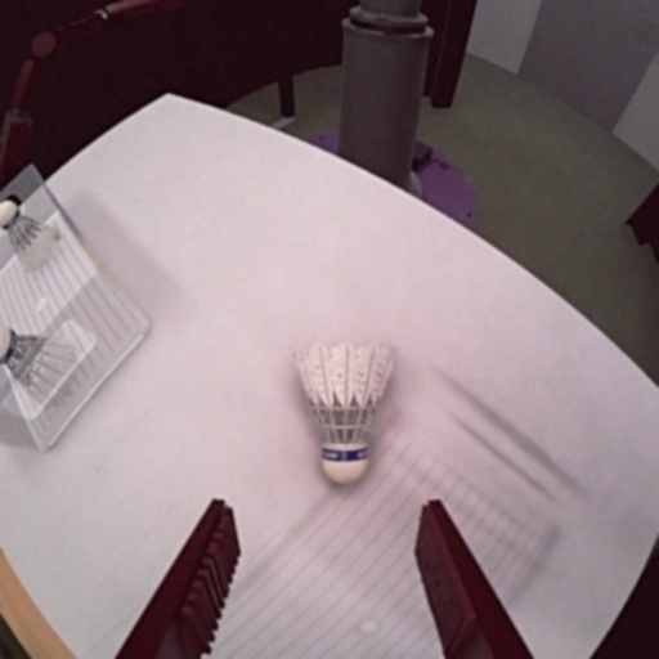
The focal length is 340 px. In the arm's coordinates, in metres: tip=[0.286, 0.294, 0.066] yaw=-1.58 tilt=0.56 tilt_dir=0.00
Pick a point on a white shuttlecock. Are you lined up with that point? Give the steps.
White shuttlecock: at (339, 465)
Where the gripper would land: (329, 503)
Gap right in the picture ≈ 0.006 m
Gap up in the picture ≈ 0.023 m
Picture right, in the arm's axes = (cos(yaw), sin(yaw)) = (cos(-1.58), sin(-1.58)) = (-0.009, -1.000)
Picture up, in the arm's axes = (-sin(yaw), cos(yaw)) = (1.000, -0.009)
Move = gap right * picture right + gap up * picture up = 0.006 * (-0.009, -1.000) + 0.023 * (1.000, -0.009) = (0.023, -0.006) m
Target = tip + move = (0.286, 0.294) + (0.023, -0.006) = (0.309, 0.288) m
Length of the move = sqrt(0.023^2 + (-0.006)^2) = 0.024 m
Lined up (within 0.02 m)? 0.024 >= 0.02, so no
